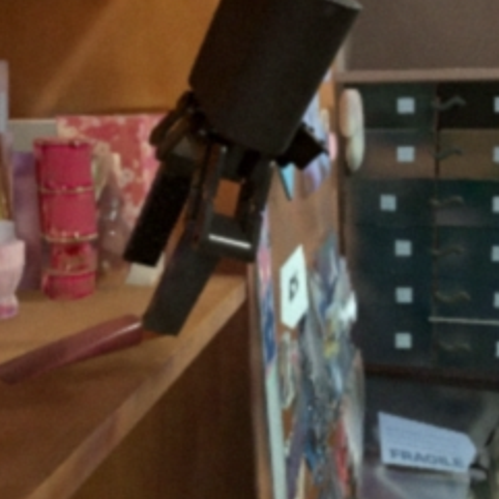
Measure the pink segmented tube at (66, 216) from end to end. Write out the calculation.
Physical span ≈ 12.0 cm
Edges: (61, 137), (72, 299)
Span in pixels = √((72 − 61)² + (299 − 137)²) = 162 px
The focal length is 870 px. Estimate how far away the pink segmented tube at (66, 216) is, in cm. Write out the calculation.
Distance from the camera = focal length × physical span / span in pixels = 870 × 12.0 / 162 = 64.4 cm
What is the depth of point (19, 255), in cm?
59.2
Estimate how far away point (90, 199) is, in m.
0.654
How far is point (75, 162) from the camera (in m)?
0.637
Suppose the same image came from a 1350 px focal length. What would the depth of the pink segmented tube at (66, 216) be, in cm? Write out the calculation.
Distance from the camera = focal length × physical span / span in pixels = 1350 × 12.0 / 162 = 100.0 cm
